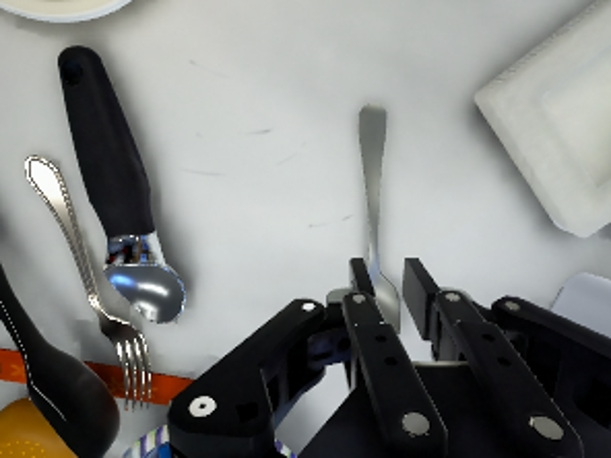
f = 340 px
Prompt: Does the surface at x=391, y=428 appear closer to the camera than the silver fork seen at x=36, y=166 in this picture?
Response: yep

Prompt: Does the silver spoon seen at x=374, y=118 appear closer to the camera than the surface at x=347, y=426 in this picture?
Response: nope

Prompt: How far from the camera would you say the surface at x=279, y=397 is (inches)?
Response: around 4.1 inches

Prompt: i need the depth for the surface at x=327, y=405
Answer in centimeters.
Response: around 28.9 centimeters

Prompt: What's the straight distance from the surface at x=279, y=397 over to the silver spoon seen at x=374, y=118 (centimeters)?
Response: around 16.8 centimeters

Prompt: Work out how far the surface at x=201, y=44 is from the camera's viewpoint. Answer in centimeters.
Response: around 20.5 centimeters

